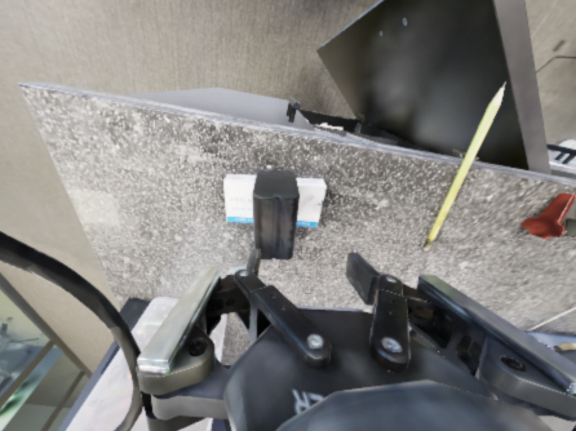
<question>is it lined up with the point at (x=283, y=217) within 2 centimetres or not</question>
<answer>No.</answer>
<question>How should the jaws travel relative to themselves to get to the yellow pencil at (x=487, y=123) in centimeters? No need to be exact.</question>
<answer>right 17, up 11, forward 5</answer>
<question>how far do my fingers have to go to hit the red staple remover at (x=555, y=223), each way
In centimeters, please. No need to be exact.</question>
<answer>right 29, up 1, forward 7</answer>
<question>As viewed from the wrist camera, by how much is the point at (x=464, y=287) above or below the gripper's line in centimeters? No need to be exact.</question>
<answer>down 12</answer>
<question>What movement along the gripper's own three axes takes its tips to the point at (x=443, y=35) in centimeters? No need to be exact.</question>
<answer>right 18, up 22, forward 13</answer>
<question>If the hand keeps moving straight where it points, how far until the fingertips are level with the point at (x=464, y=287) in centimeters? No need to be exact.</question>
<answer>14</answer>
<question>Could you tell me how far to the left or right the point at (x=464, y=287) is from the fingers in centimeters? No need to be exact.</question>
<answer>right 29</answer>
